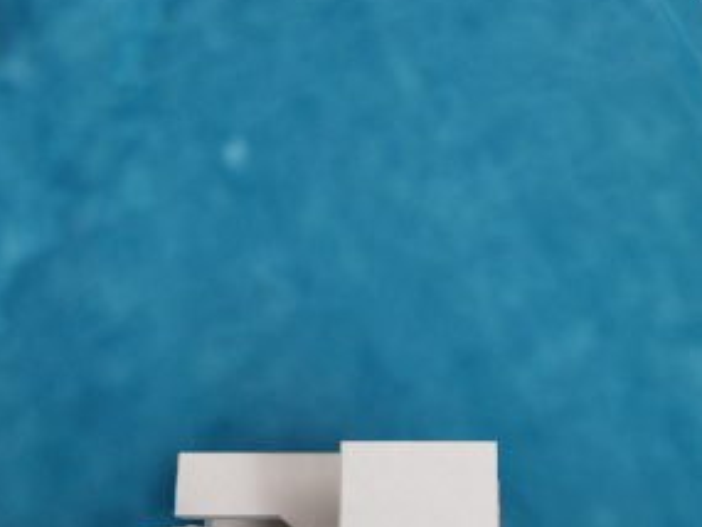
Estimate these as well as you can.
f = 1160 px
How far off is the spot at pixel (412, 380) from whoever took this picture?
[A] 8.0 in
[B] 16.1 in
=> [A] 8.0 in
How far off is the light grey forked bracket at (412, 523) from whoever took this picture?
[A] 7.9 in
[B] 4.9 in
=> [B] 4.9 in
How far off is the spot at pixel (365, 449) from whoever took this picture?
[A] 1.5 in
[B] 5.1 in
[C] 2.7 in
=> [B] 5.1 in
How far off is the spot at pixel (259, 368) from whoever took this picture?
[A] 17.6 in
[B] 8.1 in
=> [B] 8.1 in
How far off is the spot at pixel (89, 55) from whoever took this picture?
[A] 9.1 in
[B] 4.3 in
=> [A] 9.1 in
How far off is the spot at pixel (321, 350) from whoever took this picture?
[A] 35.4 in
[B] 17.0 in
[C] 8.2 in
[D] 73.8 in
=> [C] 8.2 in
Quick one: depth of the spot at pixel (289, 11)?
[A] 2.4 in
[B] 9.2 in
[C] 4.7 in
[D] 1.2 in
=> [B] 9.2 in
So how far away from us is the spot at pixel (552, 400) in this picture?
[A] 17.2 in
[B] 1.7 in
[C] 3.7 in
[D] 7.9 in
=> [D] 7.9 in
